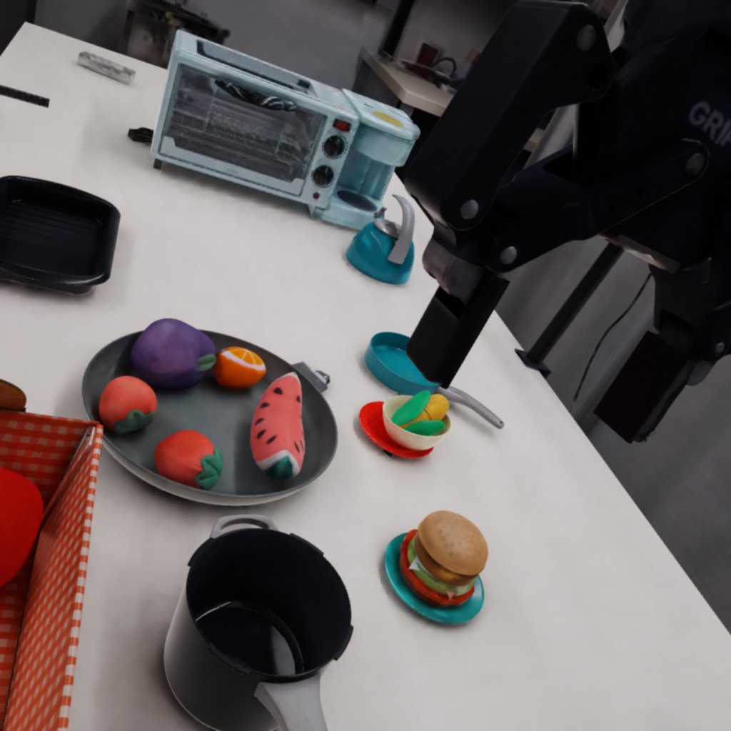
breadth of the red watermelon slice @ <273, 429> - 0.05 m.
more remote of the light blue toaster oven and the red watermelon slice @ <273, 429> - The light blue toaster oven.
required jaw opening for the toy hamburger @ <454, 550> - 0.07 m.
